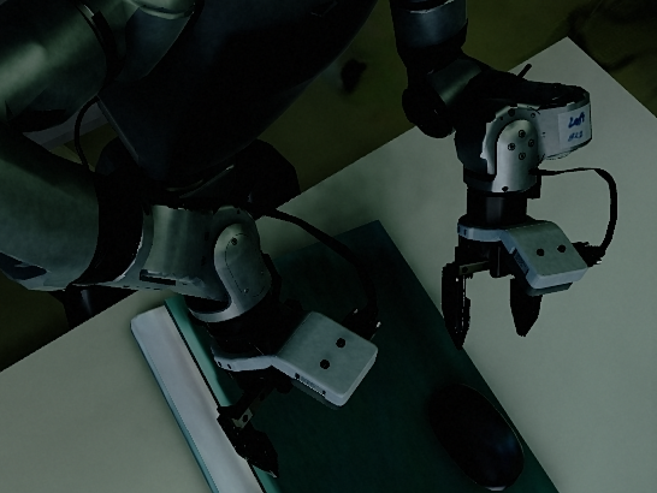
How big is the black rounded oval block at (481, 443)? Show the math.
Actual size ≈ 10.4 cm
Opposite edges: (441, 389), (512, 484)
Size in pixels = √((512 - 441)² + (484 - 389)²) = 119 px
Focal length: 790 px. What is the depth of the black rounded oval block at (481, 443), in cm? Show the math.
Distance from the camera = focal length · actual size / size in pixels = 790 · 10.4 / 119 = 69.0 cm
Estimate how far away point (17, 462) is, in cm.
65.5
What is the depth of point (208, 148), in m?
0.684
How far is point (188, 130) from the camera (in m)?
0.626
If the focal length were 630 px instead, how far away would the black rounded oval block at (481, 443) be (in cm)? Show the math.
Distance from the camera = focal length · actual size / size in pixels = 630 · 10.4 / 119 = 55.1 cm
